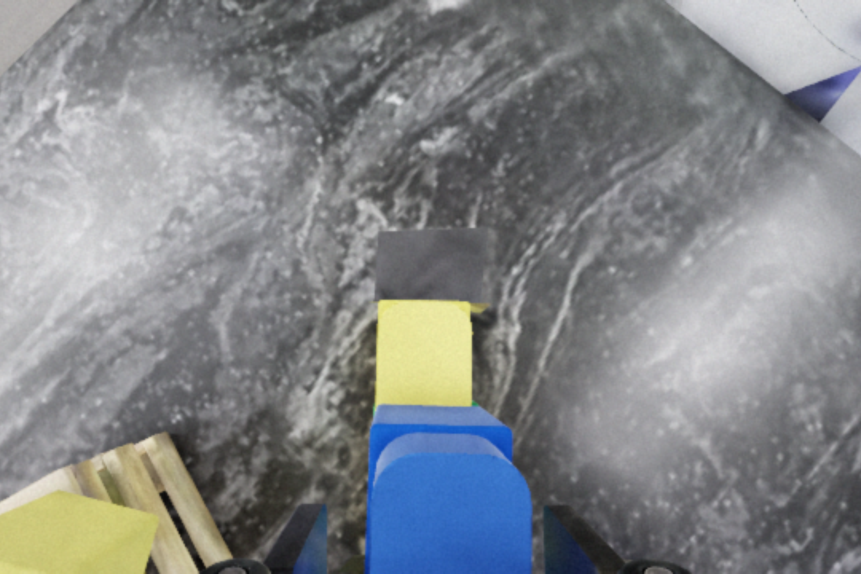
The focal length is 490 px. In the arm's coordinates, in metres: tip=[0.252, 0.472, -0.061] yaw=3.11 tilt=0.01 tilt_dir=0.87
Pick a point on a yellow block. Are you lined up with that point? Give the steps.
Yellow block: at (416, 370)
Spot straight below the gripper: (431, 513)
Error right in the picture ≈ -0.004 m
Error up in the picture ≈ 0.041 m
Picture right, in the arm's axes = (cos(yaw), sin(yaw)) = (cos(3.11), sin(3.11)) = (-1.000, 0.032)
Picture up, in the arm's axes = (-sin(yaw), cos(yaw)) = (-0.032, -1.000)
Move = error right × picture right + error up × picture up = -0.004 × (-1.000, 0.032) + 0.041 × (-0.032, -1.000) = (0.003, -0.041) m
New position = tip + move = (0.252, 0.472) + (0.003, -0.041) = (0.255, 0.431) m
Length of the move = √(0.003² + (-0.041)²) = 0.041 m
Lined up (within 0.02 m)? 0.041 ≥ 0.02, so no
